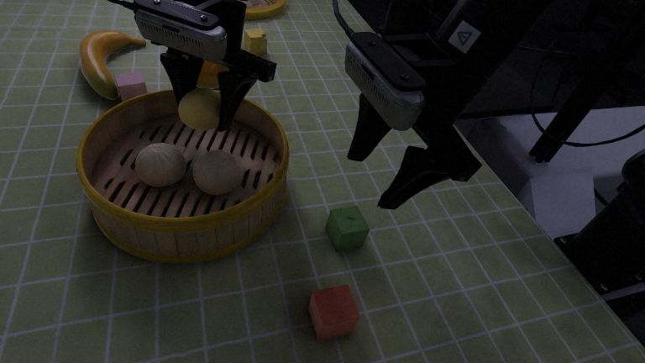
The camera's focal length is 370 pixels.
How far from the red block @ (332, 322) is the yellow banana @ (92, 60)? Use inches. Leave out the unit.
19.8
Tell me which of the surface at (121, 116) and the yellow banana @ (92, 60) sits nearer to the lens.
surface at (121, 116)
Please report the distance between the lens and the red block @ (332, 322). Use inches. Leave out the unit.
12.8
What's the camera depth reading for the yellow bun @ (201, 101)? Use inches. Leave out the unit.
16.4
